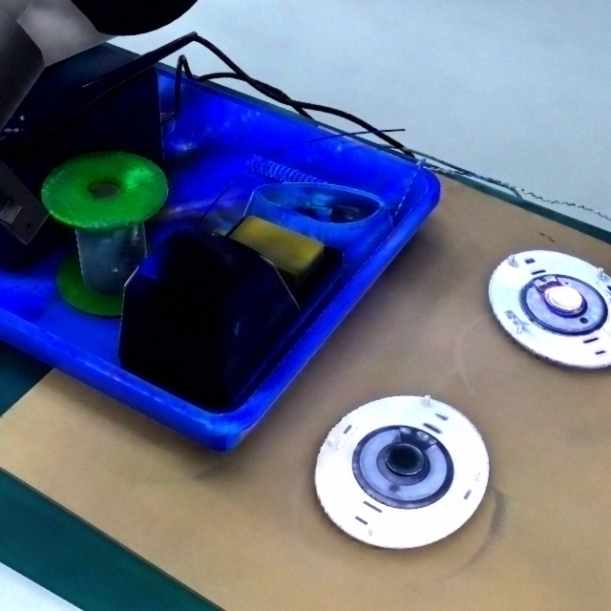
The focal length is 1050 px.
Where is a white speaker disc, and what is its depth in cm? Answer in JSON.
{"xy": [406, 495], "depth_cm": 46.8}
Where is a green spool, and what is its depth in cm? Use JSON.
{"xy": [108, 208], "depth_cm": 50.8}
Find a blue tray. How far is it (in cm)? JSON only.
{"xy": [36, 307], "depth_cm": 54.4}
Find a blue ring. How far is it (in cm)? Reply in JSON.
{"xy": [364, 227], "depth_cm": 57.0}
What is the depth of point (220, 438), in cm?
47.3
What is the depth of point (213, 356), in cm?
46.6
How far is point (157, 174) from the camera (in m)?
0.53
